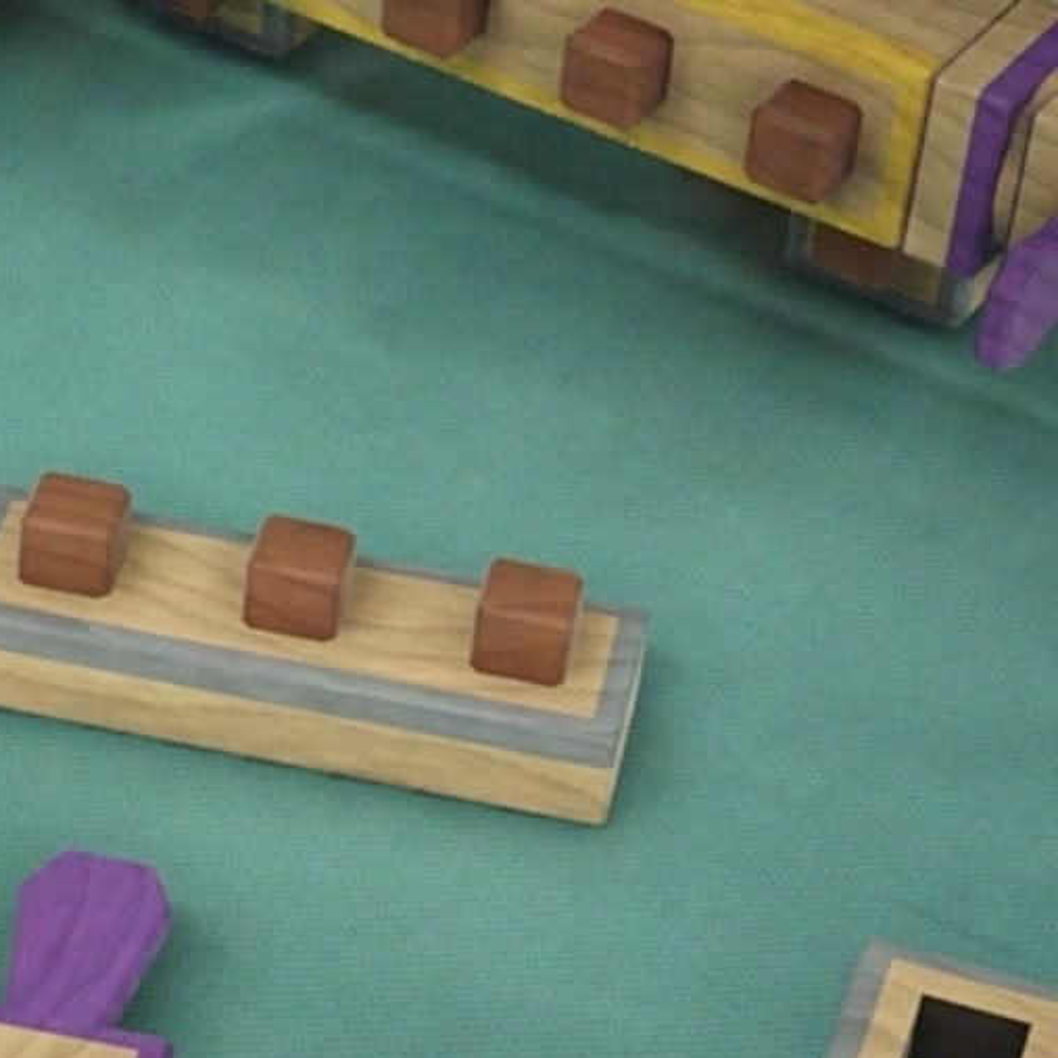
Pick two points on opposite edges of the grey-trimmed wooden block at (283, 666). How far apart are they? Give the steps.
Physical span ≈ 3.3 cm
Opposite edges: (265, 759), (312, 522)
Apparent span = √((312 − 265)² + (759 − 522)²) = 242 px
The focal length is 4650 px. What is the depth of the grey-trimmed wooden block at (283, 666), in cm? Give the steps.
Distance = focal length × physical span / apparent span = 4650 × 3.3 / 242 = 63.4 cm
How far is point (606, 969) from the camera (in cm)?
61.4
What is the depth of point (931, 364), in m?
0.733
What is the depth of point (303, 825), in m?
0.633
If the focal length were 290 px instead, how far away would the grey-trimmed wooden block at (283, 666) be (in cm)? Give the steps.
Distance = focal length × physical span / apparent span = 290 × 3.3 / 242 = 4.0 cm
